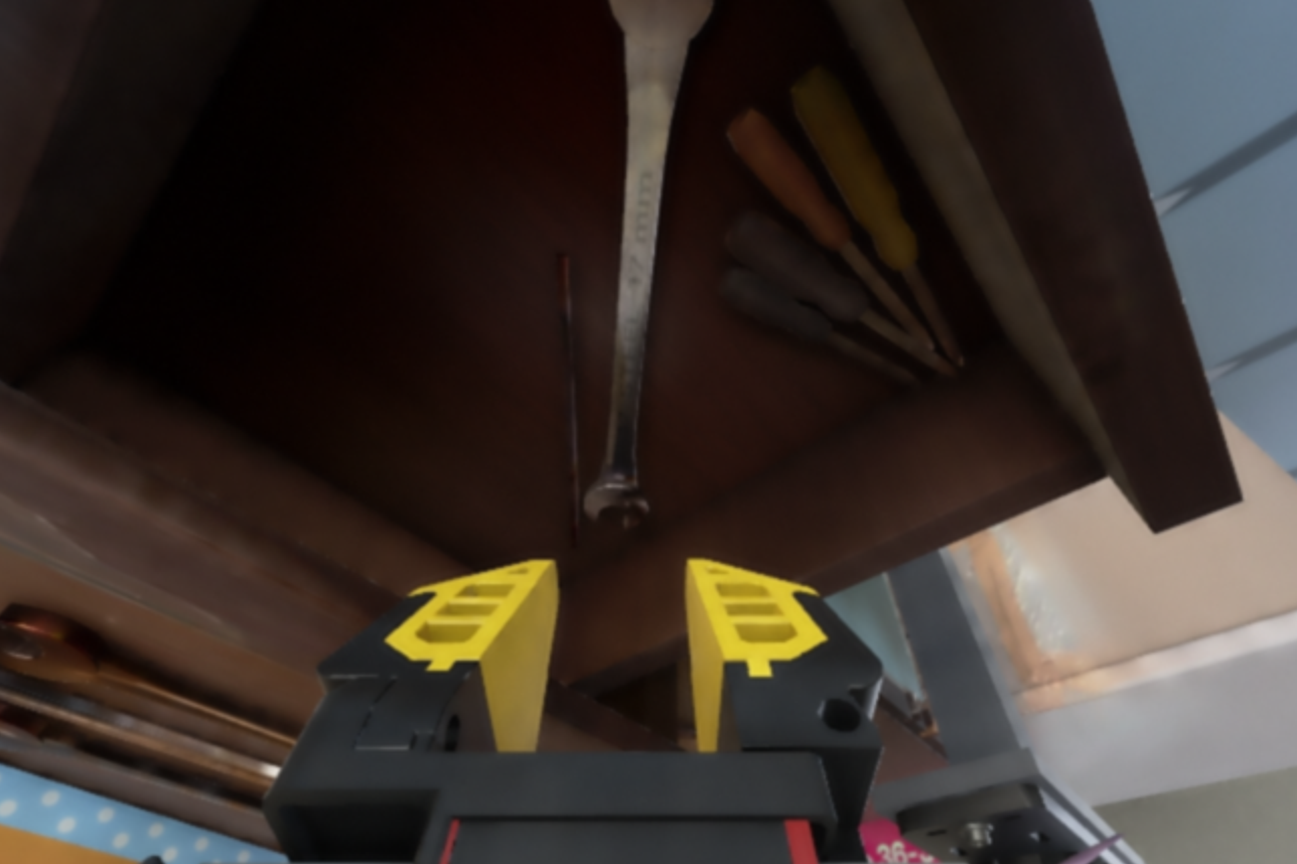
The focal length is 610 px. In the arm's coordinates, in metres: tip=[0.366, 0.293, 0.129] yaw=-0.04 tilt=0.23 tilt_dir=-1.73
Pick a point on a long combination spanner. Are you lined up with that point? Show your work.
Long combination spanner: pixel (61, 643)
Where the gripper would land: (642, 312)
Gap right in the picture ~ -0.189 m
Gap up in the picture ~ -0.048 m
Picture right, in the arm's axes = (cos(yaw), sin(yaw)) = (cos(-0.04), sin(-0.04)) = (0.999, -0.040)
Picture up, in the arm's axes = (-sin(yaw), cos(yaw)) = (0.040, 0.999)
Move = gap right * picture right + gap up * picture up = -0.189 * (0.999, -0.040) + (-0.048) * (0.040, 0.999) = (-0.191, -0.040) m
Goal = tip + move = (0.366, 0.293) + (-0.191, -0.040) = (0.175, 0.253) m
Length of the move = sqrt((-0.191)**2 + (-0.040)**2) = 0.195 m
Lined up (within 0.02 m)? 0.195 >= 0.02, so no
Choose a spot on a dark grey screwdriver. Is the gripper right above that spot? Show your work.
Dark grey screwdriver: pixel (754, 289)
Where the gripper would land: (642, 312)
Gap right in the picture ~ 0.047 m
Gap up in the picture ~ 0.014 m
Picture right, in the arm's axes = (cos(yaw), sin(yaw)) = (cos(-0.04), sin(-0.04)) = (0.999, -0.040)
Picture up, in the arm's axes = (-sin(yaw), cos(yaw)) = (0.040, 0.999)
Move = gap right * picture right + gap up * picture up = 0.047 * (0.999, -0.040) + 0.014 * (0.040, 0.999) = (0.048, 0.012) m
Goal = tip + move = (0.366, 0.293) + (0.048, 0.012) = (0.414, 0.305) m
Length of the move = sqrt(0.048**2 + 0.012**2) = 0.049 m
Lined up (within 0.02 m)? 0.049 >= 0.02, so no
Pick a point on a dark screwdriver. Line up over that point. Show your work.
Dark screwdriver: pixel (790, 258)
Where the gripper would land: (642, 312)
Gap right in the picture ~ 0.060 m
Gap up in the picture ~ 0.029 m
Picture right, in the arm's axes = (cos(yaw), sin(yaw)) = (cos(-0.04), sin(-0.04)) = (0.999, -0.040)
Picture up, in the arm's axes = (-sin(yaw), cos(yaw)) = (0.040, 0.999)
Move = gap right * picture right + gap up * picture up = 0.060 * (0.999, -0.040) + 0.029 * (0.040, 0.999) = (0.061, 0.027) m
Goal = tip + move = (0.366, 0.293) + (0.061, 0.027) = (0.427, 0.320) m
Length of the move = sqrt(0.061**2 + 0.027**2) = 0.067 m
Lined up before moving (within 0.02 m)? 0.067 >= 0.02, so no
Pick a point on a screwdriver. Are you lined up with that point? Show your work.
Screwdriver: pixel (756, 137)
Where the gripper would land: (642, 312)
Gap right in the picture ~ 0.042 m
Gap up in the picture ~ 0.072 m
Picture right, in the arm's axes = (cos(yaw), sin(yaw)) = (cos(-0.04), sin(-0.04)) = (0.999, -0.040)
Picture up, in the arm's axes = (-sin(yaw), cos(yaw)) = (0.040, 0.999)
Move = gap right * picture right + gap up * picture up = 0.042 * (0.999, -0.040) + 0.072 * (0.040, 0.999) = (0.045, 0.070) m
Goal = tip + move = (0.366, 0.293) + (0.045, 0.070) = (0.411, 0.363) m
Length of the move = sqrt(0.045**2 + 0.070**2) = 0.083 m
Lined up (within 0.02 m)? 0.083 >= 0.02, so no
